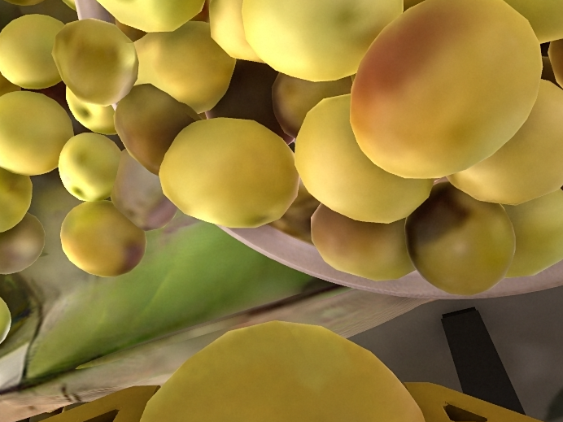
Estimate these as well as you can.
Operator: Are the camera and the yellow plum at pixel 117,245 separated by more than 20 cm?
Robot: yes
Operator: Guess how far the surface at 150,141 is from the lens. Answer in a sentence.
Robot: Seen from the camera, the surface at 150,141 lies at a depth of 19.0 cm.
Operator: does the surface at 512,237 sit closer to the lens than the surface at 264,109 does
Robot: yes
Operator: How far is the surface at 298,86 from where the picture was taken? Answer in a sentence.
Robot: Relative to the camera, the surface at 298,86 sits at a depth of 19.3 cm.
